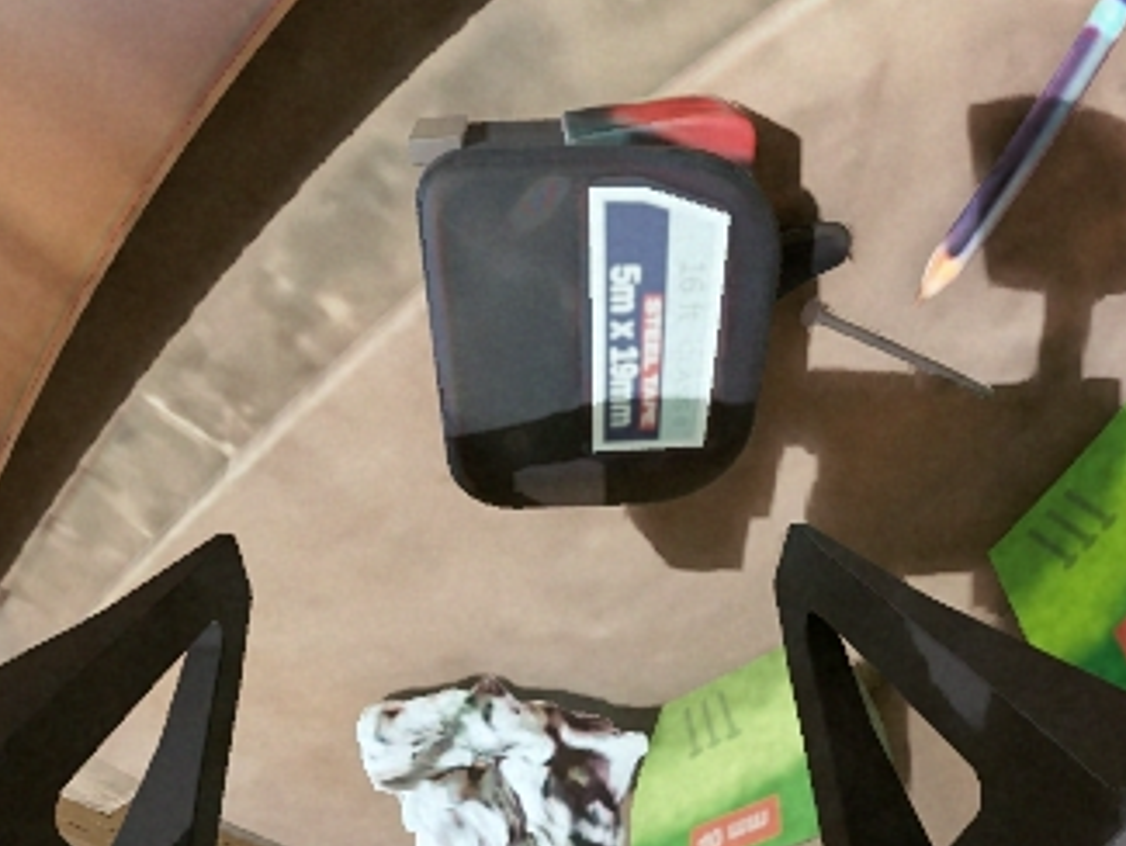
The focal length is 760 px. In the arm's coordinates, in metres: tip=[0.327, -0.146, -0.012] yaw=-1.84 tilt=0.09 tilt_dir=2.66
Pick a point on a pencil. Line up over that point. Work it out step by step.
Pencil: pixel (1058, 109)
Going straight down, the gripper lands at: (514, 408)
Error right in the picture: about 0.120 m
Error up in the picture: about 0.068 m
Picture right, in the arm's axes = (cos(yaw), sin(yaw)) = (cos(-1.84), sin(-1.84)) = (-0.266, -0.964)
Picture up, in the arm's axes = (-sin(yaw), cos(yaw)) = (0.964, -0.266)
Move = error right * picture right + error up * picture up = 0.120 * (-0.266, -0.964) + 0.068 * (0.964, -0.266) = (0.034, -0.134) m
New position = tip + move = (0.327, -0.146) + (0.034, -0.134) = (0.361, -0.280) m
Length of the move = sqrt(0.034^2 + (-0.134)^2) = 0.138 m
Lined up to begin with (within 0.02 m)? 0.138 >= 0.02, so no
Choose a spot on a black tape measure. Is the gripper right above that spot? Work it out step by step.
Black tape measure: pixel (653, 289)
Going straight down, the gripper lands at: (514, 408)
Error right in the picture: about 0.026 m
Error up in the picture: about 0.027 m
Picture right, in the arm's axes = (cos(yaw), sin(yaw)) = (cos(-1.84), sin(-1.84)) = (-0.266, -0.964)
Picture up, in the arm's axes = (-sin(yaw), cos(yaw)) = (0.964, -0.266)
Move = error right * picture right + error up * picture up = 0.026 * (-0.266, -0.964) + 0.027 * (0.964, -0.266) = (0.019, -0.032) m
New position = tip + move = (0.327, -0.146) + (0.019, -0.032) = (0.346, -0.178) m
Length of the move = sqrt(0.019^2 + (-0.032)^2) = 0.037 m
Lined up (within 0.02 m)? 0.037 >= 0.02, so no
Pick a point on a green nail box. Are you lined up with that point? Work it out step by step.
Green nail box: pixel (1124, 559)
Going straight down, the gripper lands at: (514, 408)
Error right in the picture: about 0.179 m
Error up in the picture: about -0.043 m
Picture right, in the arm's axes = (cos(yaw), sin(yaw)) = (cos(-1.84), sin(-1.84)) = (-0.266, -0.964)
Picture up, in the arm's axes = (-sin(yaw), cos(yaw)) = (0.964, -0.266)
Move = error right * picture right + error up * picture up = 0.179 * (-0.266, -0.964) + (-0.043) * (0.964, -0.266) = (-0.089, -0.161) m
New position = tip + move = (0.327, -0.146) + (-0.089, -0.161) = (0.238, -0.307) m
Length of the move = sqrt((-0.089)^2 + (-0.161)^2) = 0.184 m
Lined up (within 0.02 m)? 0.184 >= 0.02, so no
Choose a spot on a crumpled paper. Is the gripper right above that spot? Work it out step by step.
Crumpled paper: pixel (455, 785)
Going straight down, the gripper lands at: (514, 408)
Error right in the picture: about -0.021 m
Error up in the picture: about -0.158 m
Picture right, in the arm's axes = (cos(yaw), sin(yaw)) = (cos(-1.84), sin(-1.84)) = (-0.266, -0.964)
Picture up, in the arm's axes = (-sin(yaw), cos(yaw)) = (0.964, -0.266)
Move = error right * picture right + error up * picture up = -0.021 * (-0.266, -0.964) + (-0.158) * (0.964, -0.266) = (-0.147, 0.062) m
New position = tip + move = (0.327, -0.146) + (-0.147, 0.062) = (0.180, -0.084) m
Length of the move = sqrt((-0.147)^2 + 0.062^2) = 0.160 m
Lined up (within 0.02 m)? 0.160 >= 0.02, so no
